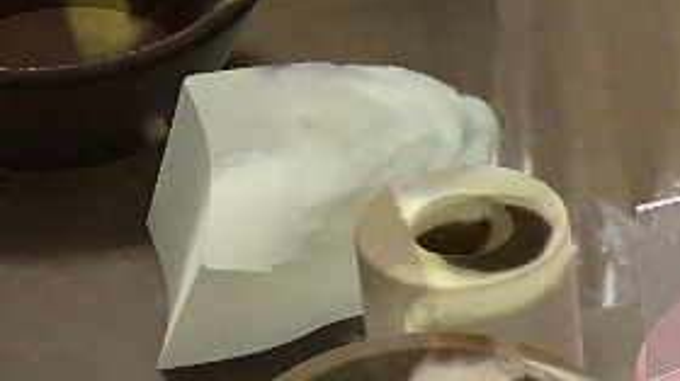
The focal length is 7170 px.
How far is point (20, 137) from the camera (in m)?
1.887
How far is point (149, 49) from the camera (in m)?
1.874
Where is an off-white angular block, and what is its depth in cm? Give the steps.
Position in the image: (290, 231)
Opposite edges: (316, 63), (337, 320)
Apparent size = sqrt((337 - 316)^2 + (320 - 63)^2) = 258 px
Actual size ≈ 6.7 cm
Depth = focal length * actual size / apparent size = 7170 * 6.7 / 258 = 186.2 cm
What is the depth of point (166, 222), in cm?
186.4
